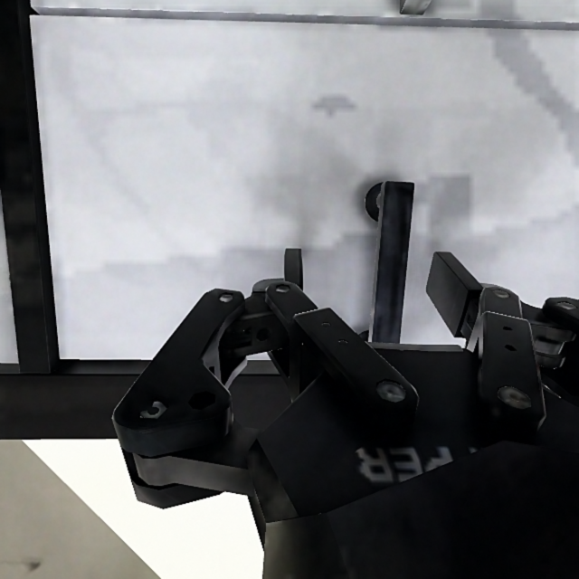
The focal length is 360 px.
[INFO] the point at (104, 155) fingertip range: 13.4 cm.
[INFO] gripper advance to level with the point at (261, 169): 2.6 cm.
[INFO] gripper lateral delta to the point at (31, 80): Left 15.6 cm.
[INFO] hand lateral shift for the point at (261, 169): Left 4.9 cm.
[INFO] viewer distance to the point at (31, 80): 16.8 cm.
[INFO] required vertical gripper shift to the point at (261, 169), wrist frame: Up 3.9 cm.
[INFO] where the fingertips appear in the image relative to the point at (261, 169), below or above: Below.
